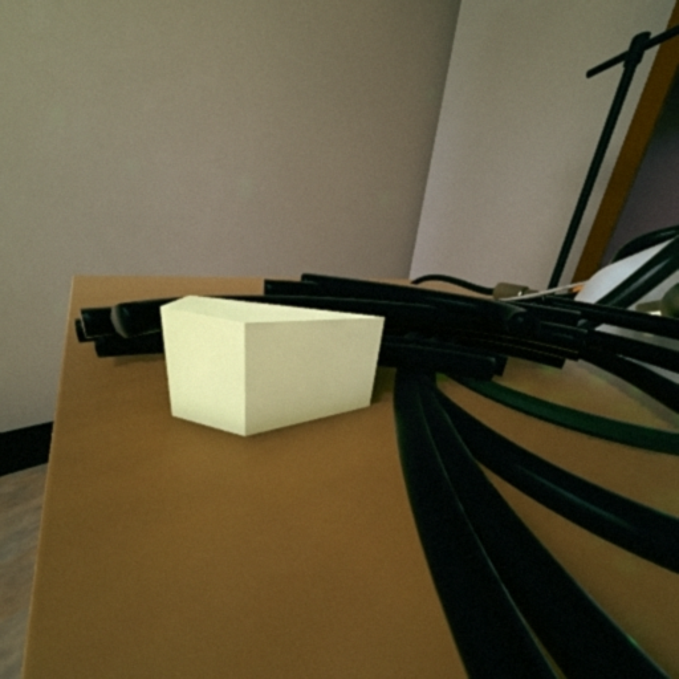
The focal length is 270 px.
(1) How far from the camera would you say the cream-white block at (257,365) is, in centimeters?
Solution: 7.3cm
(2) Please verify whether the lens is less than 300cm from the point at (292,155).
Solution: yep
(3) How much further from the camera does the point at (45,429) appear to be than the point at (349,674), in centimeters?
Solution: 95.9cm
